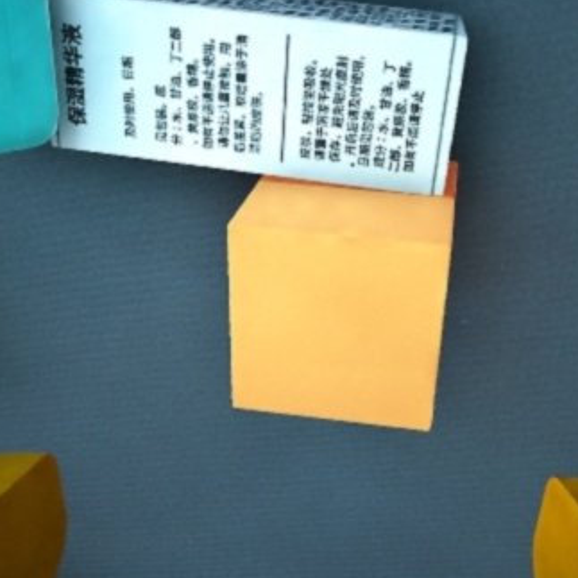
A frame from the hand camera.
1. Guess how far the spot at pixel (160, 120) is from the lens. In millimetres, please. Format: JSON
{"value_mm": 134}
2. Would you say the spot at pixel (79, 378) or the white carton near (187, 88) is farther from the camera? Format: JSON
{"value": "spot at pixel (79, 378)"}
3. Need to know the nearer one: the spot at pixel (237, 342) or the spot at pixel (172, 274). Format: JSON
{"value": "spot at pixel (237, 342)"}
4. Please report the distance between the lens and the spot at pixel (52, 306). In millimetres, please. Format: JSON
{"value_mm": 187}
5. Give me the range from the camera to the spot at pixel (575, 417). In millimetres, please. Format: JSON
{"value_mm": 172}
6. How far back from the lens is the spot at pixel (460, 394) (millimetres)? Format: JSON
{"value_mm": 174}
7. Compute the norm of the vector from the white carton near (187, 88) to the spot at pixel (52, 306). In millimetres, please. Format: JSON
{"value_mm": 76}
